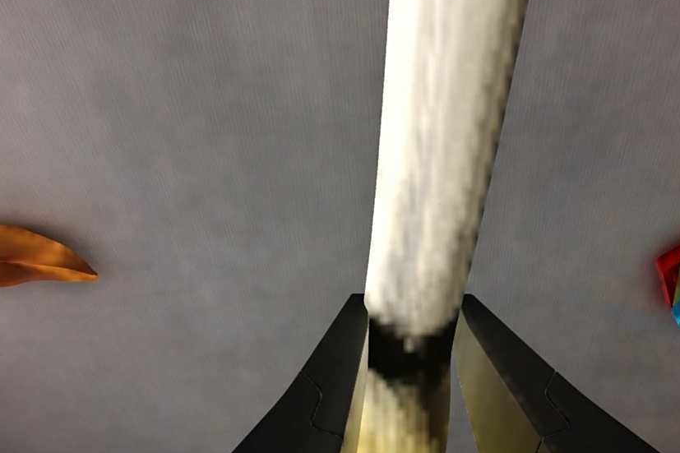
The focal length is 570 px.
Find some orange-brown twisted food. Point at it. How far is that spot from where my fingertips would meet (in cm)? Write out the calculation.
Where the fingertips would meet: at (415, 303), depth ≈ 14.1 cm
Orange-brown twisted food: at (2, 253), depth ≈ 21.4 cm
Ahead = object depth − fingertip depth = 21.4 − 14.1 = 7.3 cm
Right of the fingertips ≈ -14.8 cm
Down from the fingertips ≈ -1.4 cm
Straight-line distance = √(ahead² + right² + down²) = √(7.3² + (-14.8)² + (-1.4)²) = 16.6 cm
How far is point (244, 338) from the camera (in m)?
0.273
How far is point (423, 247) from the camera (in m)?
0.108
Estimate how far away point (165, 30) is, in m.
0.176
